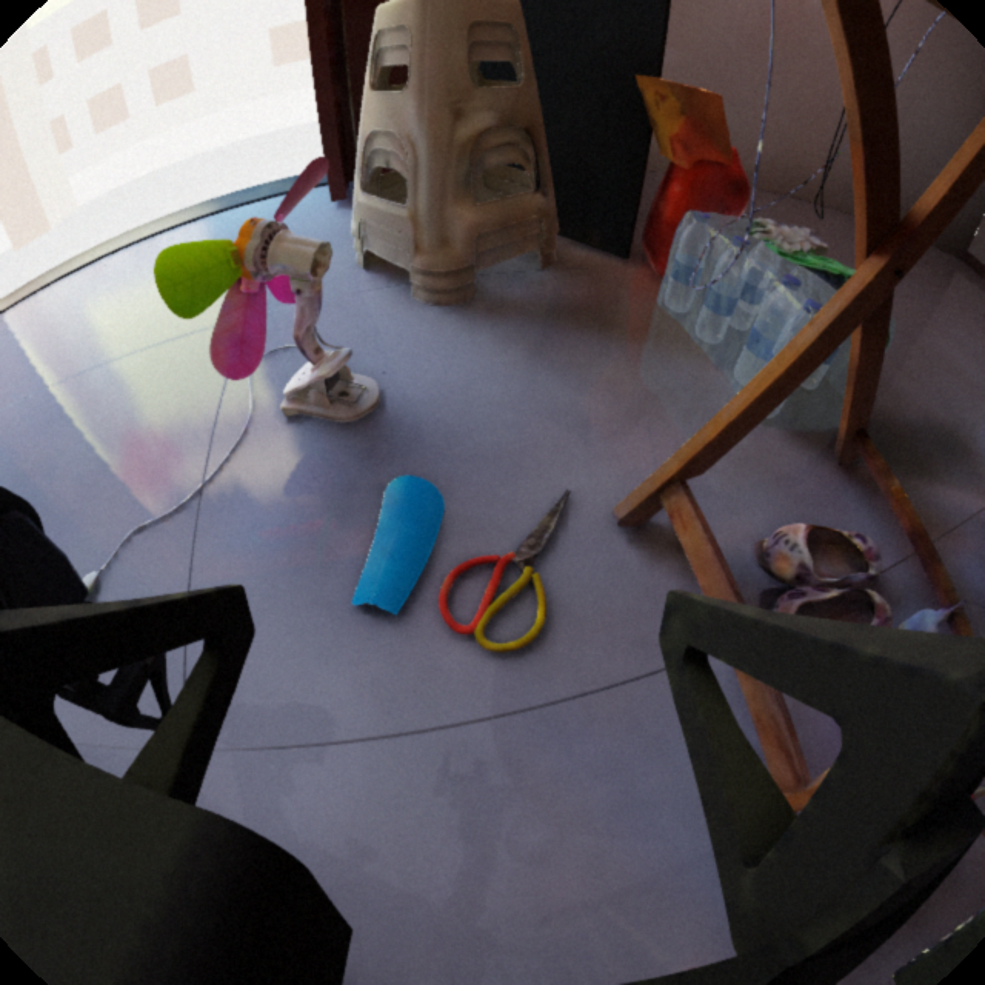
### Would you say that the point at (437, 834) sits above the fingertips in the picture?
No.

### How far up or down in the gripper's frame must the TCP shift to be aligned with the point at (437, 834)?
It's 31.9cm down in the gripper's frame.

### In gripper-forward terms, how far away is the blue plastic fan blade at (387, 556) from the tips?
That'd be 33.2cm.

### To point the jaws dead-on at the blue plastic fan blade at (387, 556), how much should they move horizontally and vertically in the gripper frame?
Go 9.9cm to the left and 14.4cm down.

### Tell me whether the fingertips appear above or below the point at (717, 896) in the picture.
In the picture, the fingertips are above the point at (717, 896).

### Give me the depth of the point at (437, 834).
I'd estimate 31.5cm.

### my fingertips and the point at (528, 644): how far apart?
Approximately 34.6cm.

